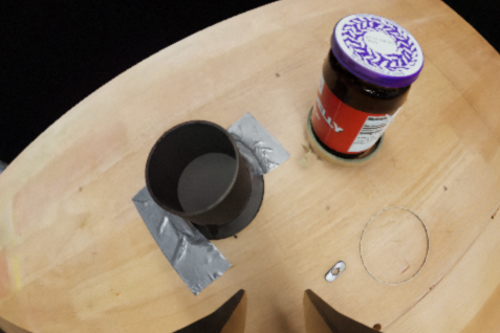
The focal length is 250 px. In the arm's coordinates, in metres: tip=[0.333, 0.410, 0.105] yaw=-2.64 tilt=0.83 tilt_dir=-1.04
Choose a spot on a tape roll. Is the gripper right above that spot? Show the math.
Tape roll: pixel (354, 163)
Going straight down, the gripper lands at: (277, 274)
Error right in the picture ≈ 0.075 m
Error up in the picture ≈ 0.102 m
Picture right, in the arm's axes = (cos(yaw), sin(yaw)) = (cos(-2.64), sin(-2.64)) = (-0.877, -0.481)
Picture up, in the arm's axes = (-sin(yaw), cos(yaw)) = (0.481, -0.877)
Move = error right × picture right + error up × picture up = 0.075 × (-0.877, -0.481) + 0.102 × (0.481, -0.877) = (-0.017, -0.126) m
New position = tip + move = (0.333, 0.410) + (-0.017, -0.126) = (0.316, 0.284) m
Length of the move = √((-0.017)² + (-0.126)²) = 0.127 m
Lined up (within 0.02 m)? 0.127 ≥ 0.02, so no
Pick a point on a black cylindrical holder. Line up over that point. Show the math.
Black cylindrical holder: pixel (211, 168)
Going straight down, the gripper lands at: (277, 274)
Error right in the picture ≈ -0.067 m
Error up in the picture ≈ 0.104 m
Picture right, in the arm's axes = (cos(yaw), sin(yaw)) = (cos(-2.64), sin(-2.64)) = (-0.877, -0.481)
Picture up, in the arm's axes = (-sin(yaw), cos(yaw)) = (0.481, -0.877)
Move = error right × picture right + error up × picture up = -0.067 × (-0.877, -0.481) + 0.104 × (0.481, -0.877) = (0.109, -0.059) m
New position = tip + move = (0.333, 0.410) + (0.109, -0.059) = (0.442, 0.351) m
Length of the move = √(0.109² + (-0.059)²) = 0.124 m
Lined up already (within 0.02 m)? 0.124 ≥ 0.02, so no
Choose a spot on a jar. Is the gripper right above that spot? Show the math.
Jar: pixel (360, 103)
Going straight down, the gripper lands at: (277, 274)
Error right in the picture ≈ 0.057 m
Error up in the picture ≈ 0.114 m
Picture right, in the arm's axes = (cos(yaw), sin(yaw)) = (cos(-2.64), sin(-2.64)) = (-0.877, -0.481)
Picture up, in the arm's axes = (-sin(yaw), cos(yaw)) = (0.481, -0.877)
Move = error right × picture right + error up × picture up = 0.057 × (-0.877, -0.481) + 0.114 × (0.481, -0.877) = (0.005, -0.127) m
New position = tip + move = (0.333, 0.410) + (0.005, -0.127) = (0.338, 0.283) m
Length of the move = √(0.005² + (-0.127)²) = 0.127 m
Lined up (within 0.02 m)? 0.127 ≥ 0.02, so no
